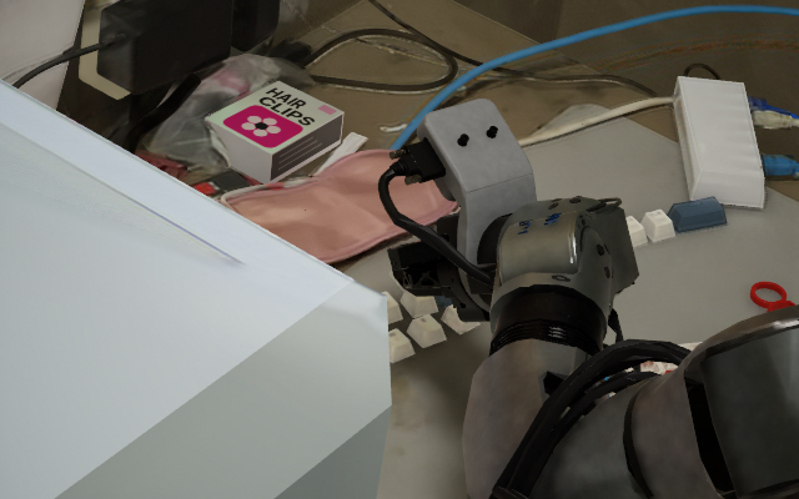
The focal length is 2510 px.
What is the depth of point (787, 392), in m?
1.006
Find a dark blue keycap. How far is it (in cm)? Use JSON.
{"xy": [679, 218], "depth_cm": 163.4}
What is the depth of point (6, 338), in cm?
88.4
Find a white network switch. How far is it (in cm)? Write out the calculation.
Position in the image: (728, 136)
Edges: (681, 148), (755, 136)
Size in the image = sqrt((755 - 681)**2 + (148 - 136)**2) = 75 px
Physical size ~ 5.0 cm
Depth = focal length * physical size / size in the image = 2510 * 5.0 / 75 = 167.3 cm
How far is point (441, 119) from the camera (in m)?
1.396
